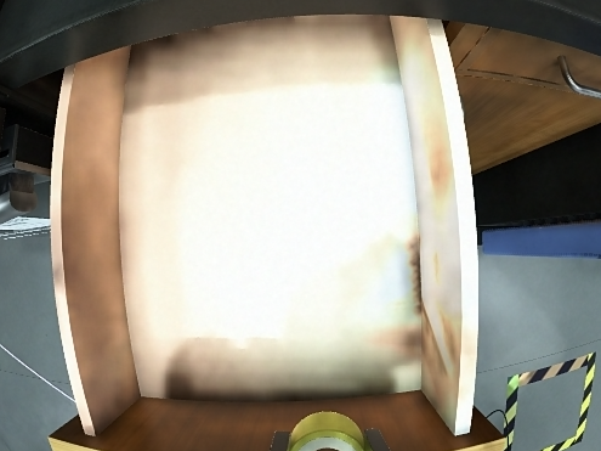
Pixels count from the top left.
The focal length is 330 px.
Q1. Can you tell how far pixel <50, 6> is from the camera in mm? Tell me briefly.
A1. 143 mm, roughly.

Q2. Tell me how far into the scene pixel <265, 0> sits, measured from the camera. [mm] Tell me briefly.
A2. Estimated at 157 mm.

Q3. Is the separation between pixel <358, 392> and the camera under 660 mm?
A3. yes

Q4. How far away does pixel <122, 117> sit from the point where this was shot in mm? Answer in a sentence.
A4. The depth is 283 mm.

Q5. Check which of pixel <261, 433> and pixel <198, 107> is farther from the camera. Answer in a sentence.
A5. Pixel <198, 107> sits farther back.

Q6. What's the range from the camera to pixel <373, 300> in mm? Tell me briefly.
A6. 267 mm.

